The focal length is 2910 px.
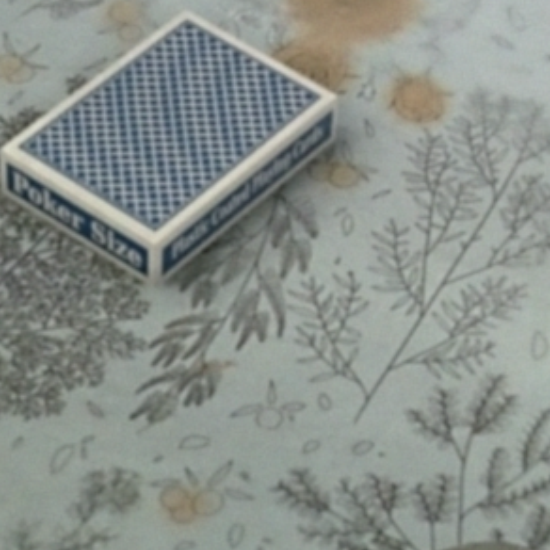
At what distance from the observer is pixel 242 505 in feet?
2.77

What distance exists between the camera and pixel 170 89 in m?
0.94

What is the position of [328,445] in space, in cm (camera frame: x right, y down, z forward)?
(1.6, 5.0, 86.0)

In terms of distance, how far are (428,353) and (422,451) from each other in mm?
39

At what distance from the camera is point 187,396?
87.1cm

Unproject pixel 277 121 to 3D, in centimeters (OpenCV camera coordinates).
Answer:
(0.1, -4.9, 92.8)

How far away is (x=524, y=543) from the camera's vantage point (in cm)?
83.7

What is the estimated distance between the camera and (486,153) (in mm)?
950

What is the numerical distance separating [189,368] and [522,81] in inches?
6.78

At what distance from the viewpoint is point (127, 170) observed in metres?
0.91

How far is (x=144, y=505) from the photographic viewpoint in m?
0.84

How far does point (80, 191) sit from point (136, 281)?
0.03 meters

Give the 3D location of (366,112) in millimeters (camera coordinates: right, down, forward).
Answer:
(30, -54, 961)

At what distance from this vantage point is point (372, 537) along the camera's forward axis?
83.6 centimetres

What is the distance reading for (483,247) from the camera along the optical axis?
920mm
